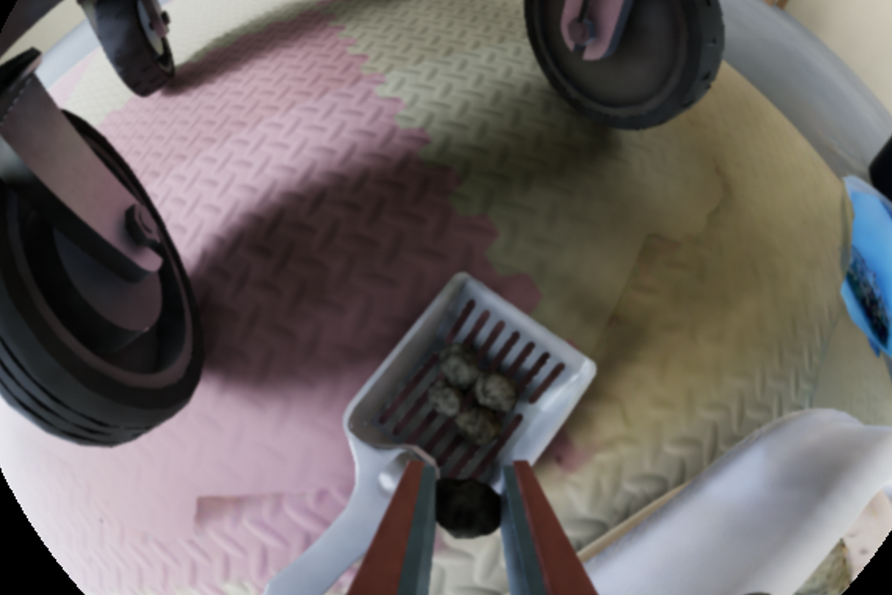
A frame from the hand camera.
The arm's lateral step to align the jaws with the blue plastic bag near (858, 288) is 41.9 centimetres right.
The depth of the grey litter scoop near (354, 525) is 11.5 centimetres.
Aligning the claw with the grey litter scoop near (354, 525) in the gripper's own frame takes 4.8 centimetres left and 5.0 centimetres down.
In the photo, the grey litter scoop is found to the left of the gripper.
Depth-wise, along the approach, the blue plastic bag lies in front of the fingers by 12.1 centimetres.
